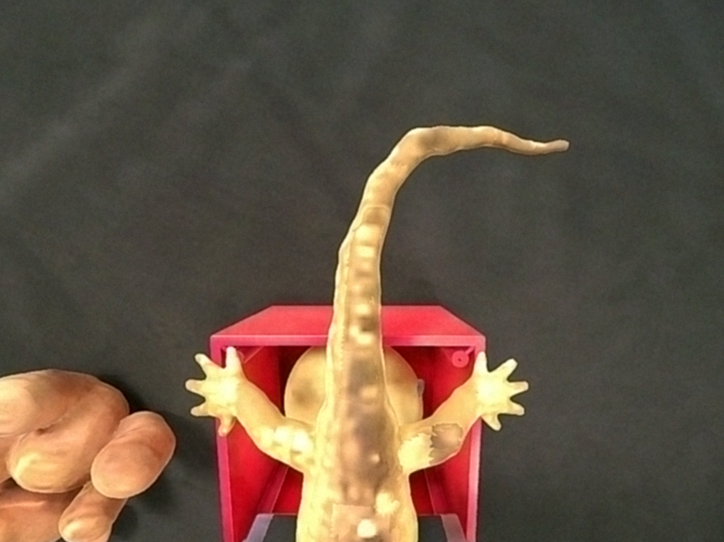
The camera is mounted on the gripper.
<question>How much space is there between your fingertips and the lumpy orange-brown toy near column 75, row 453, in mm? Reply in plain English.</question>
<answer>That's about 163 millimetres.</answer>
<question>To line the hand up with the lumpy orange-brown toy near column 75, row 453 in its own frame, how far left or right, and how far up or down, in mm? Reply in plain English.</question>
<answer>Go 146 millimetres to the left and 16 millimetres down.</answer>
